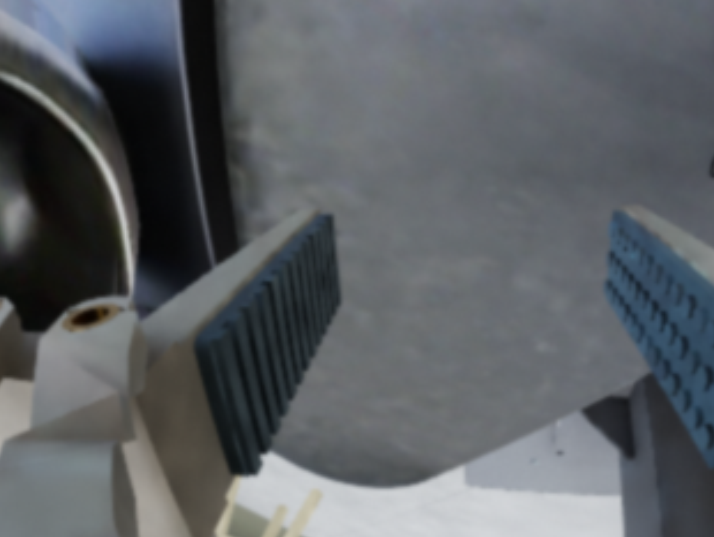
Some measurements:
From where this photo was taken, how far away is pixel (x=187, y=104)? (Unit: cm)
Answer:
18.8 centimeters.
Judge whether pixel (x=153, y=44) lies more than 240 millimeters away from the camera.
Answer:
No.
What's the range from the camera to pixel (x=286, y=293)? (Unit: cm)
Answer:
7.3 centimeters.
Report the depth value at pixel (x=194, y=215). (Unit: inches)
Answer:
8.8 inches.
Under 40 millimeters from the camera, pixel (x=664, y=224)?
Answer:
No.
